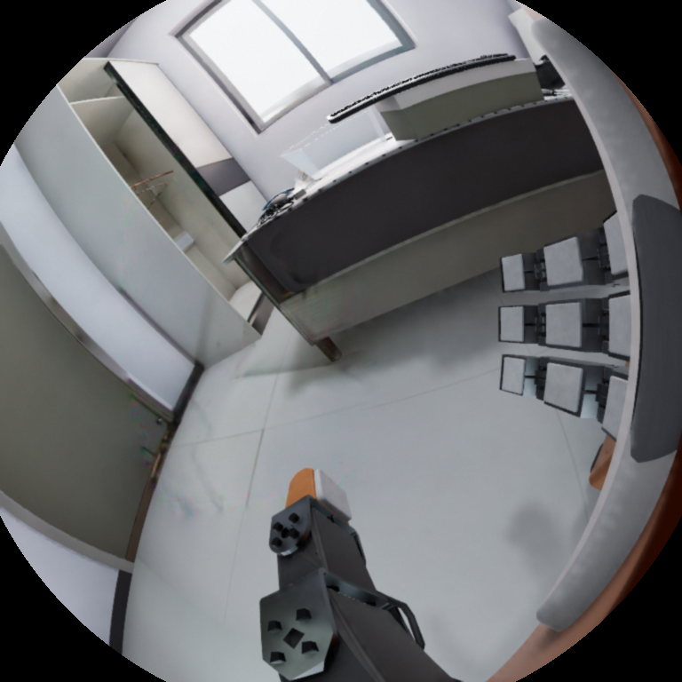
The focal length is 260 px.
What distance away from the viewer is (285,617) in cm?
3.9

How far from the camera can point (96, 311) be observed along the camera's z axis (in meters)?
0.939

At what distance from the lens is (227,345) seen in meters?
1.331

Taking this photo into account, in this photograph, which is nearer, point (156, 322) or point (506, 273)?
point (506, 273)

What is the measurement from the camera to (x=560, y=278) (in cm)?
12.0

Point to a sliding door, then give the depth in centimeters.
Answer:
[245,202], 155.5 centimeters

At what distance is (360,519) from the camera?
1.494ft

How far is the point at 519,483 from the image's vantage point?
34.0 centimetres

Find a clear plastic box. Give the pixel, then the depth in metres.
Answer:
(347, 141), 0.574 metres

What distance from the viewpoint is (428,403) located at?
1.853ft

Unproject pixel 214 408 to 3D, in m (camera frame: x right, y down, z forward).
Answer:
(-0.582, 0.308, 1.093)

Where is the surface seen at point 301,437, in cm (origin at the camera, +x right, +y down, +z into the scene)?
(-11.1, 27.1, 70.3)

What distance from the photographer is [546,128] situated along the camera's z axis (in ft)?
1.008

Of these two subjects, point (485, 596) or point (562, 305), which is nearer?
point (562, 305)

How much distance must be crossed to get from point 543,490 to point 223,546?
802 mm

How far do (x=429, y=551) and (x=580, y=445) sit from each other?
1.083 feet

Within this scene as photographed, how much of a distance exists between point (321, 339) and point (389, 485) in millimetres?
458

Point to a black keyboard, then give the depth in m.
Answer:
[391,91], 0.310 m

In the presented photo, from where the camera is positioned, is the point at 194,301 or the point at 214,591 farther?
the point at 194,301

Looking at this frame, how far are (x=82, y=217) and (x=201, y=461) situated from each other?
4.426 feet
